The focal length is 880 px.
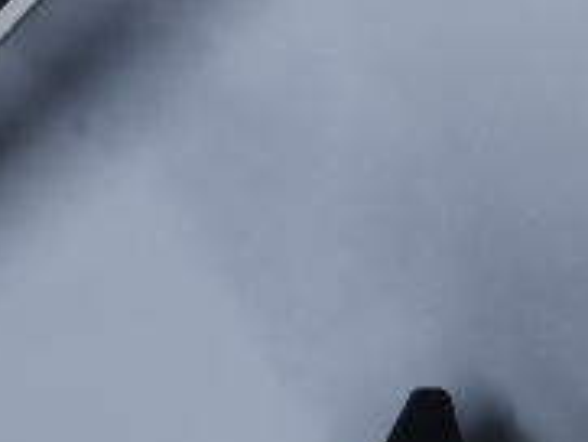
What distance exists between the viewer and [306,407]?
13.9 cm

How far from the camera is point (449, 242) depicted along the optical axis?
5.44 inches

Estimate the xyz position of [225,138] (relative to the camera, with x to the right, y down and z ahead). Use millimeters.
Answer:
(-10, -13, 146)

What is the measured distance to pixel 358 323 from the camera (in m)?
0.139

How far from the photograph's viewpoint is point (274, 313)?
0.141 meters

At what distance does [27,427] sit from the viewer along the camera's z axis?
0.482ft

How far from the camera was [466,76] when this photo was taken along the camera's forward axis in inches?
5.45

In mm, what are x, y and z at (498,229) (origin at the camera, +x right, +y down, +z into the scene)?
(32, 1, 136)

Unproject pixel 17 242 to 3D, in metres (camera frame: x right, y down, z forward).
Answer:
(-0.041, 0.004, 0.149)

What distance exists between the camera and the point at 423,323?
0.449 feet

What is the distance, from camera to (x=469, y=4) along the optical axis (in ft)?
0.452

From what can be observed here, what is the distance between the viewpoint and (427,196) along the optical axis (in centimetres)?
14.0
